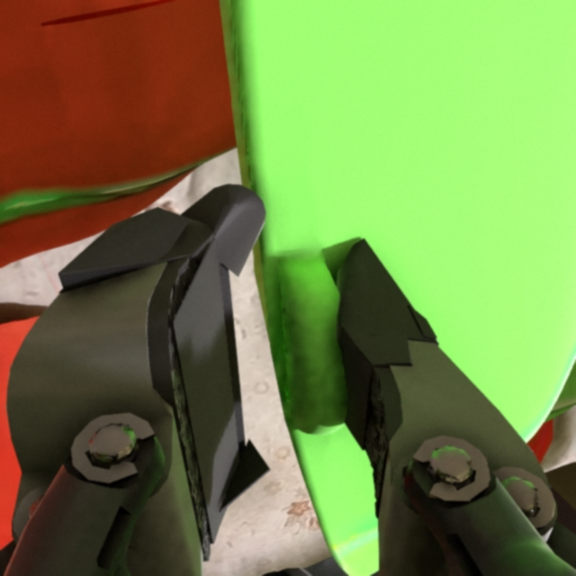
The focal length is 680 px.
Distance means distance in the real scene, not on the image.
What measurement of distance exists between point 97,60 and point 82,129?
0.057 feet

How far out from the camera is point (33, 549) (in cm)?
6.3

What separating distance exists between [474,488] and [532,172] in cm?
9.1

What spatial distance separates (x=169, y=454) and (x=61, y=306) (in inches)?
0.88

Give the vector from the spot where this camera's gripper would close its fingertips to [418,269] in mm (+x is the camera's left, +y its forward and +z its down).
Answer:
(-25, 5, -2)

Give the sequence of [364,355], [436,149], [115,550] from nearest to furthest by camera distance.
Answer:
[115,550] → [364,355] → [436,149]

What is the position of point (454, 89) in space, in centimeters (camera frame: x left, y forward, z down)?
(-3.1, 12.7, -3.7)

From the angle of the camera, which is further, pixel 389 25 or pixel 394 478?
pixel 389 25

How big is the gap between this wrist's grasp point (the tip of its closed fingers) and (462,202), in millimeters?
38

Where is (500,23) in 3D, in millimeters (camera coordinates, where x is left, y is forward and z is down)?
(-40, 129, -50)

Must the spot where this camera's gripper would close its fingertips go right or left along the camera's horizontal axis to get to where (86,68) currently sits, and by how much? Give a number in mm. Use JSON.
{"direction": "left", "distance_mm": 50}

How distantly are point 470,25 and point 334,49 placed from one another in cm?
3.1

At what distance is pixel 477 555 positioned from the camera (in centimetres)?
7.1

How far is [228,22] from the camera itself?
4.25 inches

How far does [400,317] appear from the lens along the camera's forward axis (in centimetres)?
10.8

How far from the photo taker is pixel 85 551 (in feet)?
0.21

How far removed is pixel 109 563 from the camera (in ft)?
0.22

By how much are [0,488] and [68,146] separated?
0.20m

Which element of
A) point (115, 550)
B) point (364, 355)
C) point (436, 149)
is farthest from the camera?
point (436, 149)

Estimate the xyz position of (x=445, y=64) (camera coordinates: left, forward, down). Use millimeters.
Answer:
(-29, 124, -41)

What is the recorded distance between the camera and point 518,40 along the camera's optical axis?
134 millimetres

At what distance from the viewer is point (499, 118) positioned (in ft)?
0.45

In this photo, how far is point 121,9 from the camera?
0.553ft

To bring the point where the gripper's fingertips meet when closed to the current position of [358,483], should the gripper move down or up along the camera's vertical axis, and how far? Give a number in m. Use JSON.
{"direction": "down", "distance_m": 0.044}

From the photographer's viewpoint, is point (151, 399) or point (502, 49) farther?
point (502, 49)

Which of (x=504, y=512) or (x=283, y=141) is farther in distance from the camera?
(x=283, y=141)

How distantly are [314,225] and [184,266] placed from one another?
0.117 ft
